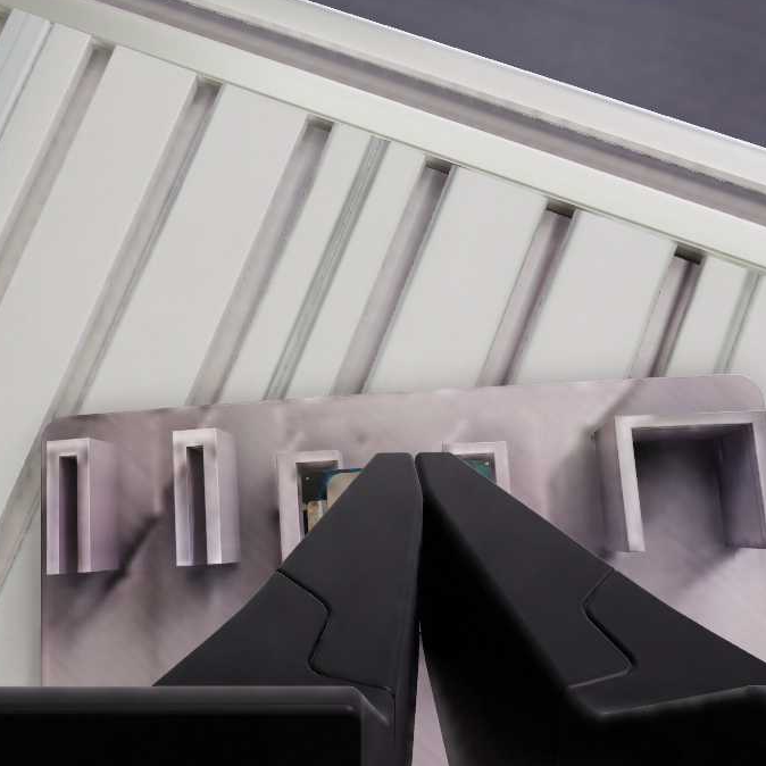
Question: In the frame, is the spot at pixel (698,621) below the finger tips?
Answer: Yes.

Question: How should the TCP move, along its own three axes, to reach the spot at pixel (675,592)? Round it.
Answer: 0.08 m right, 0.10 m down and 0.13 m forward to reach the spot at pixel (675,592).

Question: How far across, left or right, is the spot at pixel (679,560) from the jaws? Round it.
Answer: 0.09 m right.

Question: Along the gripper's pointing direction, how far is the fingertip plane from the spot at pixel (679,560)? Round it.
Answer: That'd be 0.13 m.

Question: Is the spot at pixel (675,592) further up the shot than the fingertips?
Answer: No.

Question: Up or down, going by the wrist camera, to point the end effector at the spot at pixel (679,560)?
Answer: The answer is down.

